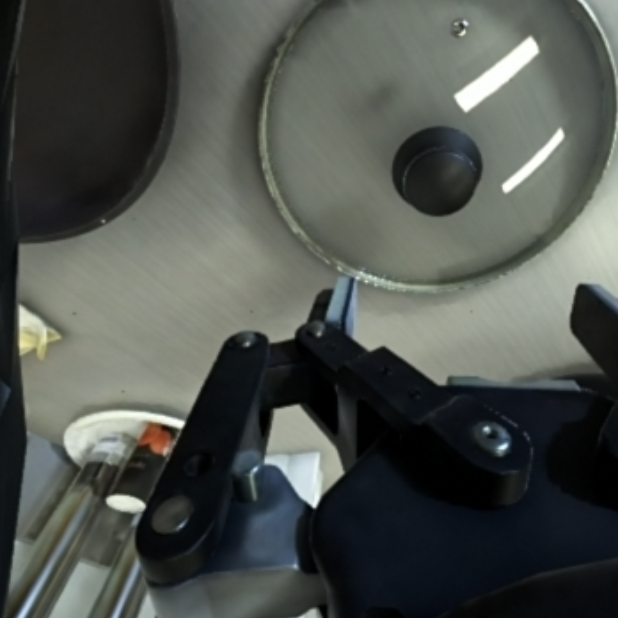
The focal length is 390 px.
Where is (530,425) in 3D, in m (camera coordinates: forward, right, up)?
(0.078, 0.047, -0.022)

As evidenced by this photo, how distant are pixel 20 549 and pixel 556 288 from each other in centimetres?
69.8

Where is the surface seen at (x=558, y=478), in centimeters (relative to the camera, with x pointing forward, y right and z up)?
(6.8, 4.5, -2.8)

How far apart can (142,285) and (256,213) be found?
0.146 metres

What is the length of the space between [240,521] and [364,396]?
30 mm

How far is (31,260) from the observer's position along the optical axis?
1.330ft

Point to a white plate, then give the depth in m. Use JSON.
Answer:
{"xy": [82, 443], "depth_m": 0.609}

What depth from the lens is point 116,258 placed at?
0.386 m

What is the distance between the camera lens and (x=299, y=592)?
7.2cm

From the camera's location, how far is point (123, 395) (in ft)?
1.784

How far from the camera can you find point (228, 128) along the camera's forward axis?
0.906 ft

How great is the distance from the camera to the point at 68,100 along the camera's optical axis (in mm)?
281

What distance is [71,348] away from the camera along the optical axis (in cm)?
49.3

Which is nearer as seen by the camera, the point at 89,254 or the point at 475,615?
the point at 475,615

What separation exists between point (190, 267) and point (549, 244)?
12.29 inches

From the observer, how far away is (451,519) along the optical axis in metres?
0.065

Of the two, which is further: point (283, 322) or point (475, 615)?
point (283, 322)
